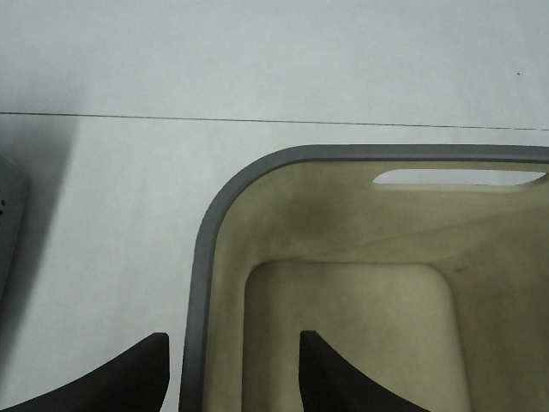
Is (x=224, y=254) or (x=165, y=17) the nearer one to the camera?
(x=224, y=254)

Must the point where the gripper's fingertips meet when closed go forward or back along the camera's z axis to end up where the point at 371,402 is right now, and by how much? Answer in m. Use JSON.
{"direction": "back", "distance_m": 0.049}

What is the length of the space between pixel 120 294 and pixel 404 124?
1.347ft

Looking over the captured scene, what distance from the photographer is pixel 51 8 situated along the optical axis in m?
0.430

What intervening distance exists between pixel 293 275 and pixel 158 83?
12.41 inches

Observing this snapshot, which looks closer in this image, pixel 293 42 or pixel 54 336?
pixel 54 336

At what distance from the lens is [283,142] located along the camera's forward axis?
384mm

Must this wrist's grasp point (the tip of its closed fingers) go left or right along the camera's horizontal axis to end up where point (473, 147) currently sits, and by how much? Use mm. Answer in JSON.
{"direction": "right", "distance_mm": 105}

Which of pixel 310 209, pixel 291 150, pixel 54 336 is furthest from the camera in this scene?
pixel 54 336

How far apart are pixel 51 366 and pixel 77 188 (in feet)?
0.621

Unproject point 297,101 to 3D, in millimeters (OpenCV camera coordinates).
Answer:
(31, -144, 409)

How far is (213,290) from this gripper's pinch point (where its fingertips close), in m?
0.026

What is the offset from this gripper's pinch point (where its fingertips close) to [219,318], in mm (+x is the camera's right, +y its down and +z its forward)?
(-12, -1, 33)

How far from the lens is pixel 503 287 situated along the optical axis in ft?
0.852

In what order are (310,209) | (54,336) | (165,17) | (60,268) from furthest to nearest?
(165,17)
(60,268)
(54,336)
(310,209)

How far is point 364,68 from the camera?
0.440 metres

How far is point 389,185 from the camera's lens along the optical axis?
0.168 meters

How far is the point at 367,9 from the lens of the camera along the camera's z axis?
0.485 meters

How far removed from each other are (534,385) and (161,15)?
1.974 ft

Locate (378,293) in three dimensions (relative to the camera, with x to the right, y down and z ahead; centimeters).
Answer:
(10.8, 9.2, 31.4)

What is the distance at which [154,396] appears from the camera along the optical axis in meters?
0.098

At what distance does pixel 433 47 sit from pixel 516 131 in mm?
172

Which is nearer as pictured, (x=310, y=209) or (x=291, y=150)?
(x=291, y=150)

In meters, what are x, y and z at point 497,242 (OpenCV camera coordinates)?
(0.173, 0.029, 0.240)

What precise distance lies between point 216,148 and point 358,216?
0.231 m

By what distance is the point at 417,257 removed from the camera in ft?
0.942

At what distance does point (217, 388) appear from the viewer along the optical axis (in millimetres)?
149
